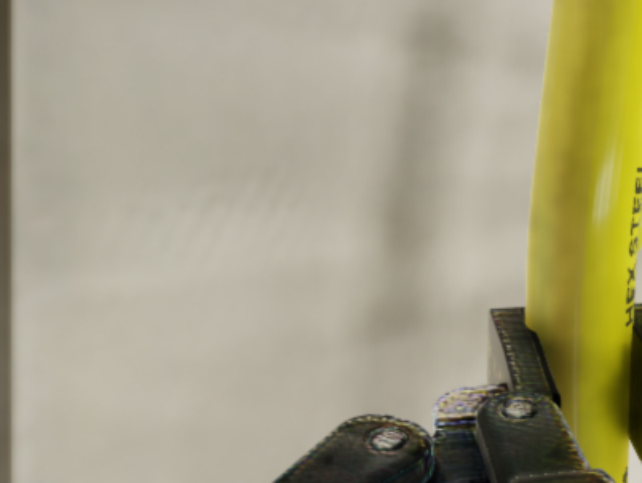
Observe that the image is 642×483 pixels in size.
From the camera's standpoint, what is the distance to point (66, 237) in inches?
5.16

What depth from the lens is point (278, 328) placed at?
16.0cm

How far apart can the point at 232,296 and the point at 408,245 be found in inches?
1.69

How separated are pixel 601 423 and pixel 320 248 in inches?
2.28

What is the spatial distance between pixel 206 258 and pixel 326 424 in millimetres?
45

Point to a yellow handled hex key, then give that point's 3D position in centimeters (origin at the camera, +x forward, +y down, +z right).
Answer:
[593,293], at (14.2, 0.8, 4.4)

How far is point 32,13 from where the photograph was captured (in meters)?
0.122

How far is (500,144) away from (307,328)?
6.3 centimetres

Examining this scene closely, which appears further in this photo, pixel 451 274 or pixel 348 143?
pixel 451 274

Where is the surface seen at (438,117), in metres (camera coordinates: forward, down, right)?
(0.179, -0.025, 0.024)

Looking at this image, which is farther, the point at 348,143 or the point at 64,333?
the point at 348,143

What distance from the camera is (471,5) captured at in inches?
7.07

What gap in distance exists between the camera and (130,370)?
142 millimetres

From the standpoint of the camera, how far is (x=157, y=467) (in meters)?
0.148

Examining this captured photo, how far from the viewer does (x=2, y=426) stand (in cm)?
13.3

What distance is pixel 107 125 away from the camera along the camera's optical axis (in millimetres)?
132

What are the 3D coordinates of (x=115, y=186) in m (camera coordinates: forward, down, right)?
(0.135, -0.008, -0.030)
